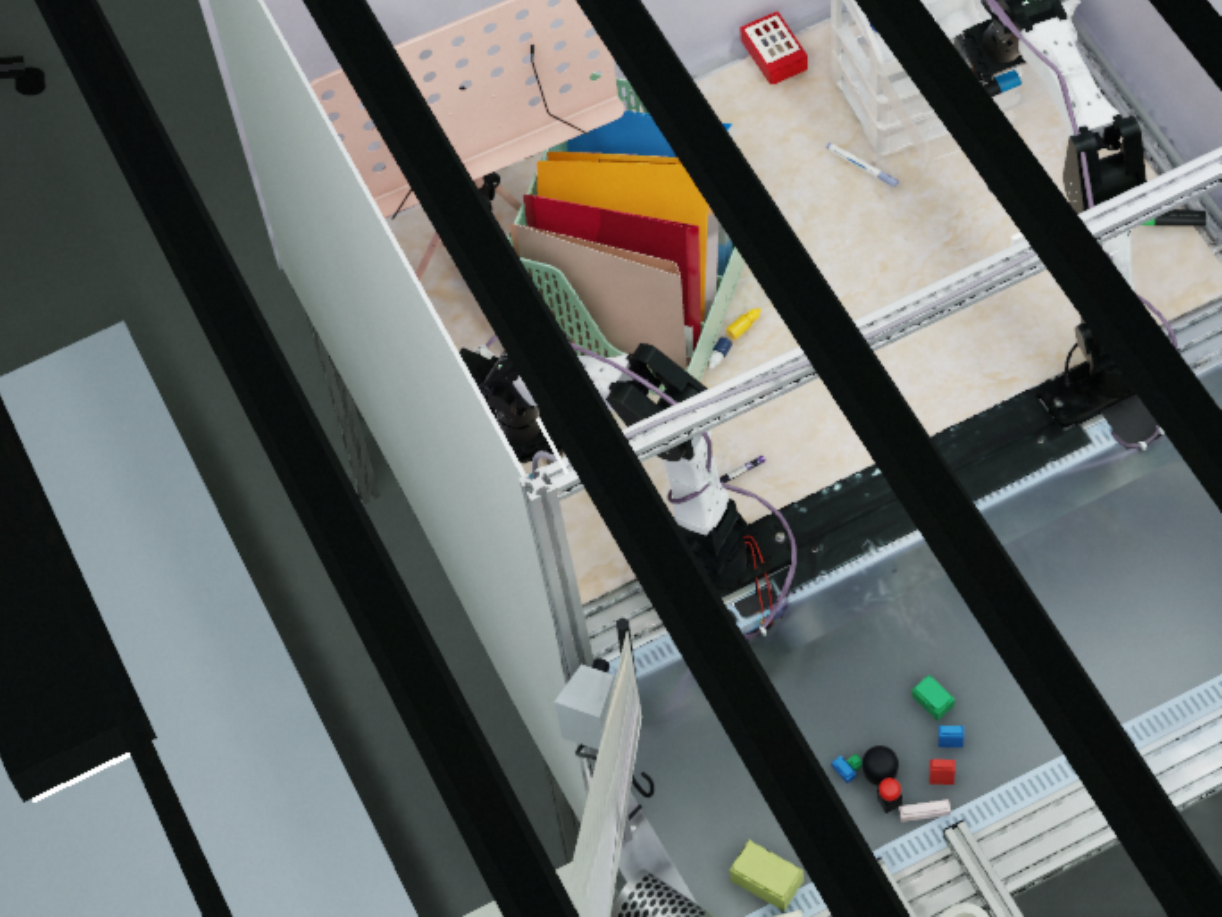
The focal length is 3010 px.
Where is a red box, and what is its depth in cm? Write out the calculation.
Position in the image: (774, 70)
Edge pixels: (755, 20), (793, 76)
Apparent size = sqrt((793 - 755)^2 + (76 - 20)^2) = 68 px
True size ≈ 10.7 cm
Depth = focal length * true size / apparent size = 3010 * 10.7 / 68 = 473.6 cm
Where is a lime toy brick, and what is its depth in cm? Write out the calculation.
Position in the image: (783, 883)
Edge pixels: (736, 858), (796, 892)
Apparent size = sqrt((796 - 736)^2 + (892 - 858)^2) = 69 px
True size ≈ 8.7 cm
Depth = focal length * true size / apparent size = 3010 * 8.7 / 69 = 379.5 cm
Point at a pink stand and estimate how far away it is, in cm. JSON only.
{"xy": [492, 124], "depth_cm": 391.8}
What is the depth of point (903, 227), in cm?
435.4
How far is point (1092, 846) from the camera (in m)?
3.811
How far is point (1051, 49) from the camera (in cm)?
392.1
